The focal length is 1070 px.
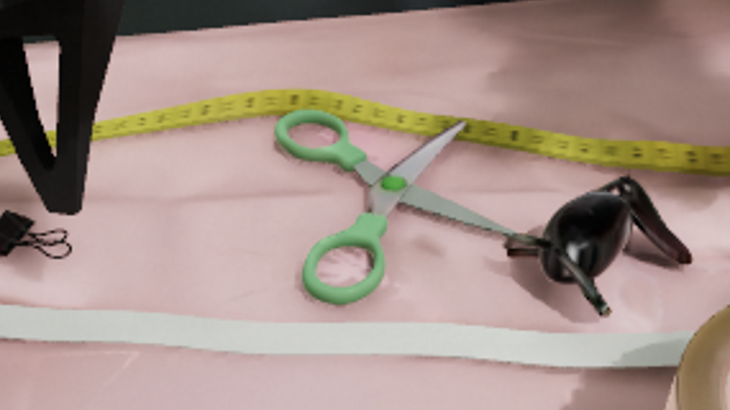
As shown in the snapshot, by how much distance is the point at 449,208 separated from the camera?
1.375ft

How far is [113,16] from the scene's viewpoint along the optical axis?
0.315m

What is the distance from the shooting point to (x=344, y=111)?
0.479 meters

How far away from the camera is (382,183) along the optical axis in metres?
0.430

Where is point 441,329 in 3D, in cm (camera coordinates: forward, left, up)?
(36.7, -2.6, -4.2)

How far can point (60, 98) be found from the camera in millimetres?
321

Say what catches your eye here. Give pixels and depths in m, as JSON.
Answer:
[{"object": "black binder clip", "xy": [11, 224], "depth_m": 0.415}, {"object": "green handled scissors", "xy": [357, 237], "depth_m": 0.403}, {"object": "yellow measuring tape", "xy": [480, 131], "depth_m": 0.462}, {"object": "white strip", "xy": [539, 349], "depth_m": 0.356}]

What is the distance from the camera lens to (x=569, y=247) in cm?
36.9

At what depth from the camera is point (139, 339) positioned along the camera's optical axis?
1.204 feet

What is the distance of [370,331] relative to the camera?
1.206 ft

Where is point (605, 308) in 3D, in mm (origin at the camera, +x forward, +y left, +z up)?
(360, -78, -34)
